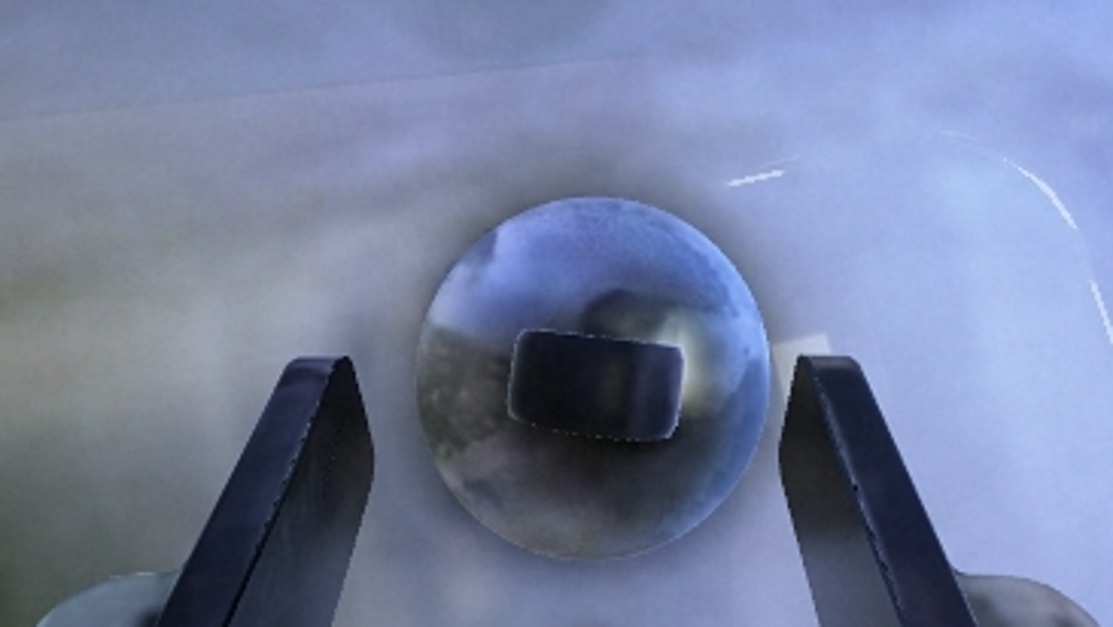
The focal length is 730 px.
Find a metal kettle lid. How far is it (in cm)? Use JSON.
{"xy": [548, 357], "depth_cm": 12.3}
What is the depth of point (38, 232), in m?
0.16
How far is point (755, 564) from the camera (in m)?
0.16
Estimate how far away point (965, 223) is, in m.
0.17
